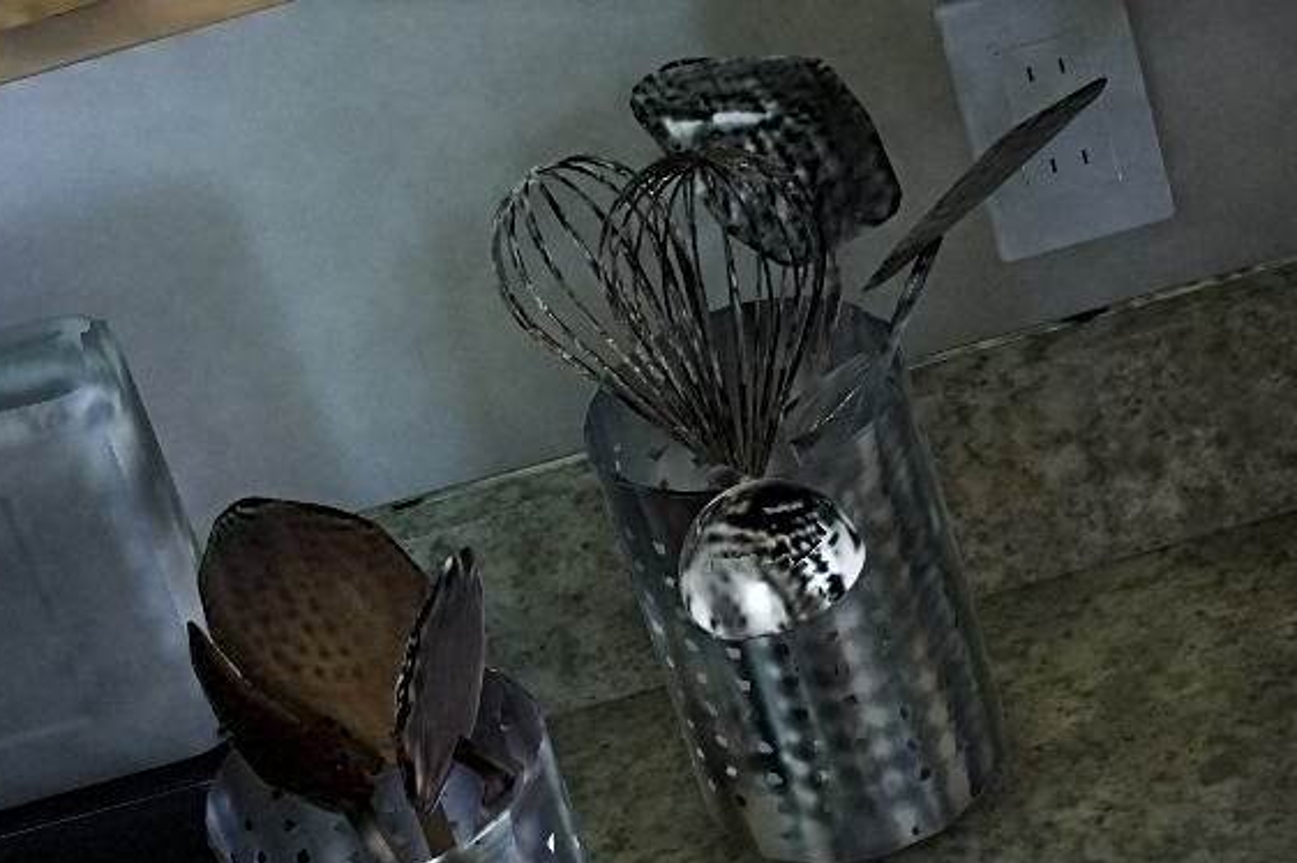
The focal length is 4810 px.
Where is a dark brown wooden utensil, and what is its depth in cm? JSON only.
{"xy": [280, 734], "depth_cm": 164.3}
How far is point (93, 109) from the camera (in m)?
1.787
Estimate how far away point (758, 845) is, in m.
1.806
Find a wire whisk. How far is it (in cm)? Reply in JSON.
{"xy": [691, 444], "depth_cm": 175.8}
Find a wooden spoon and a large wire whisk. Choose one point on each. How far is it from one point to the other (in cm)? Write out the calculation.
Wooden spoon: at (455, 684), depth ≈ 157.6 cm
Large wire whisk: at (751, 469), depth ≈ 173.5 cm
Offset across the image ≈ 13.3 cm
Depth offset = 173.5 − 157.6 = 15.9 cm
Distance = √(offset across the image² + depth offset²) = √(13.3² + 15.9²) = 20.7 cm
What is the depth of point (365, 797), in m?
1.651
